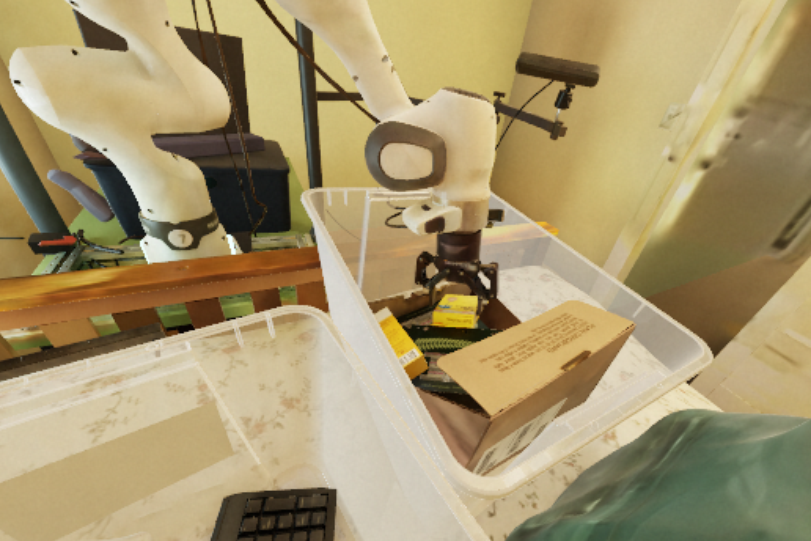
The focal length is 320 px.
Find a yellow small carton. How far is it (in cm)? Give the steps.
Location: (459, 313)
Endpoints: (434, 309), (476, 312)
Apparent size = sqrt((476 - 434)^2 + (312 - 309)^2) = 42 px
Real size ≈ 7.9 cm
Depth = focal length * real size / apparent size = 320 * 7.9 / 42 = 60.2 cm
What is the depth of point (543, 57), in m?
0.67
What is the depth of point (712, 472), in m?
0.23
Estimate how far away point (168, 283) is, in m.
0.54
